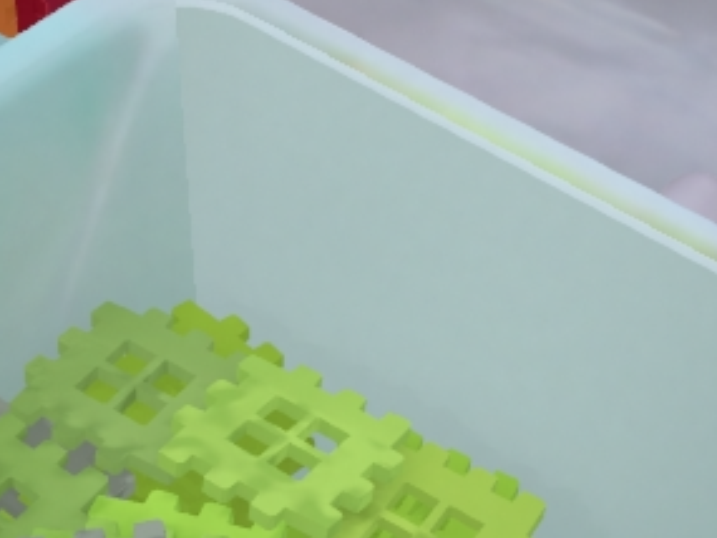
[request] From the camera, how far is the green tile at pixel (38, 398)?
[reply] 481 millimetres
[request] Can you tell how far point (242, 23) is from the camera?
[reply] 470 millimetres
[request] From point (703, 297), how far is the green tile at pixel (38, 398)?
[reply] 169 millimetres
